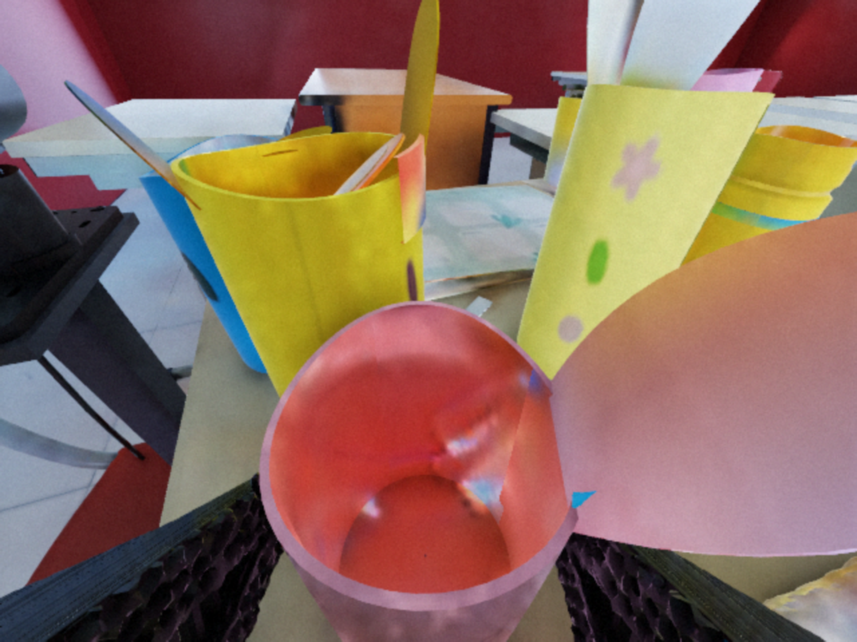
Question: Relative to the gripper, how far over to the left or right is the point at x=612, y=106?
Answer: right: 6.4 centimetres

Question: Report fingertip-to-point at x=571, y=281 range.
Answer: 11.1 centimetres

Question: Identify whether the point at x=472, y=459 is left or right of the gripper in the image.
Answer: right

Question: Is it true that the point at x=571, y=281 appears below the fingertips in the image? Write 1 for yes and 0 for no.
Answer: 0

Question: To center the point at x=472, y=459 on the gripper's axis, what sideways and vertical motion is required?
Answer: right: 1.8 centimetres, down: 1.4 centimetres

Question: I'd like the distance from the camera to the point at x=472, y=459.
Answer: 12.6 centimetres

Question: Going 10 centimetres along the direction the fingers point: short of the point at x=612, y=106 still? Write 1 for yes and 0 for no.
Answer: 0

